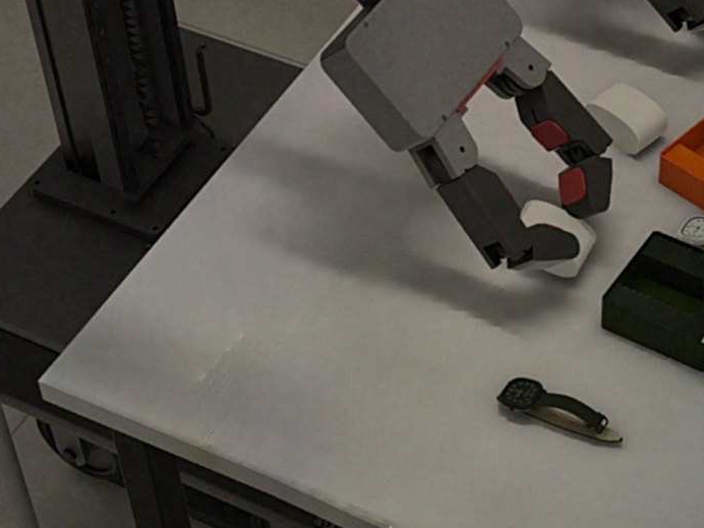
Prompt: What distance is pixel (245,2) from the camera at? Measure in m. Roughly is fine. Digits only.
Response: 3.3

Prompt: distance from camera to the black wristwatch at (590,422)? Measure in m. Roughly is fine. Digits only.
Response: 1.7

Prompt: If I drew a straight line from the black wristwatch at (590,422) to pixel (567,0), how long would it be? Measure in m. Roughly is fine. Digits only.
Response: 0.6

Prompt: Which one is more in the foreground, pixel (567,0) or pixel (262,471)?
Response: pixel (262,471)

Prompt: Compared with pixel (122,35), is pixel (605,262) closer to the camera? Answer yes or no.
Response: Yes

Prompt: quick q: pixel (169,371) farther from cam than pixel (198,54)? Answer yes or no.
Response: No

Prompt: dist pixel (198,54) to pixel (605,262)? Measure in m. Roughly is fine. Digits only.
Response: 0.7

